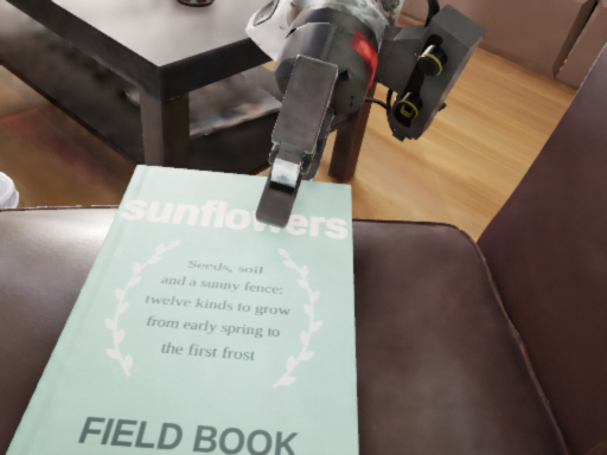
[request] Looking at this photo, what's the depth of pixel (474,274)? Reply in plain English.
[reply] Pixel (474,274) lies at roughly 438 millimetres from the camera.
[request] Determine the distance from pixel (69,185) to pixel (395,380). Reply in plain English.
[reply] The vector from pixel (69,185) to pixel (395,380) has a length of 1004 millimetres.
[request] Roughly how much farther back than pixel (276,140) is pixel (558,25)? Reply in plain English.
[reply] From the viewpoint, pixel (558,25) is farther than pixel (276,140) by approximately 1403 millimetres.
[request] depth from camera for pixel (113,168)
Reply in plain English.
[reply] Pixel (113,168) is at a depth of 1186 millimetres.
[request] Along the viewing direction, how far away is pixel (69,185)? Reply in plain English.
[reply] Along the camera's viewing axis, pixel (69,185) is 1126 millimetres out.
[request] What's the as-the-crow-flies distance from pixel (113,168) to pixel (558,25)? Reply in plain English.
[reply] The distance of pixel (113,168) from pixel (558,25) is about 1497 millimetres.
[request] Using depth, how far is pixel (474,274) from pixel (521,328)? Reply in plain English.
[reply] The real-world distance between pixel (474,274) and pixel (521,328) is approximately 56 millimetres.
[request] the depth at pixel (521,328)? Reply in plain English.
[reply] The camera depth at pixel (521,328) is 412 millimetres.
